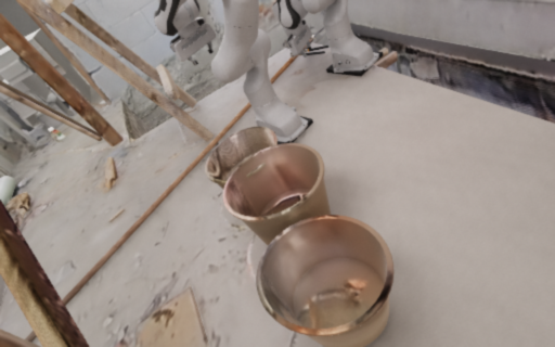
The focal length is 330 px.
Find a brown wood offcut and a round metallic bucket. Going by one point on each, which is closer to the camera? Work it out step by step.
Brown wood offcut: at (111, 165), depth: about 173.8 cm
Round metallic bucket: at (288, 185), depth: about 105.5 cm
Depths: 105.5 < 173.8
Answer: round metallic bucket
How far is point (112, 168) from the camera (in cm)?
170.5
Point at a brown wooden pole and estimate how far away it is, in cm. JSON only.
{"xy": [224, 130], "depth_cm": 154.6}
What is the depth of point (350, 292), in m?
0.746
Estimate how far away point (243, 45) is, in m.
1.068
